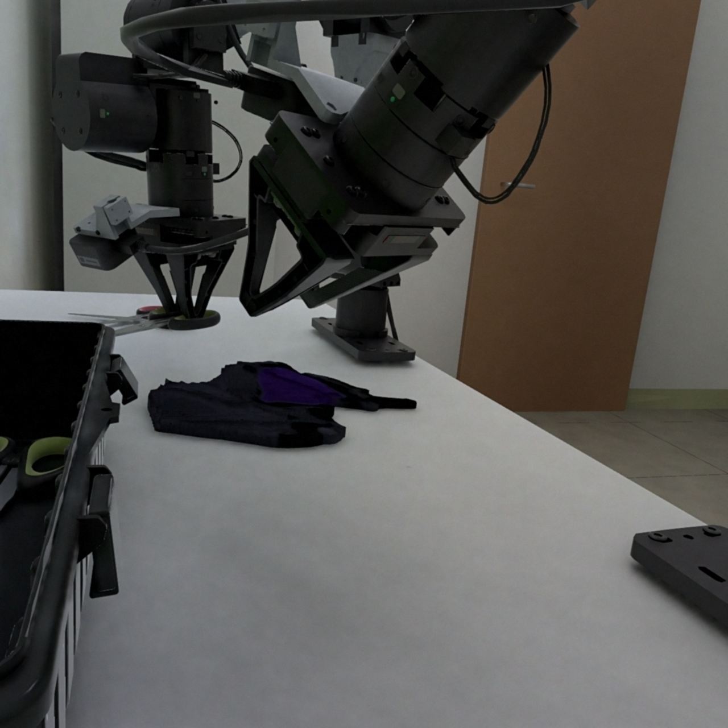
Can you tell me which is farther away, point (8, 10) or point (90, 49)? point (90, 49)
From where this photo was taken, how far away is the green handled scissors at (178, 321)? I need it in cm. 62.2 centimeters
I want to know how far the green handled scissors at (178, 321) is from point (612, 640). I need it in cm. 44.9 centimeters
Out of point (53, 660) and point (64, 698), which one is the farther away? point (64, 698)
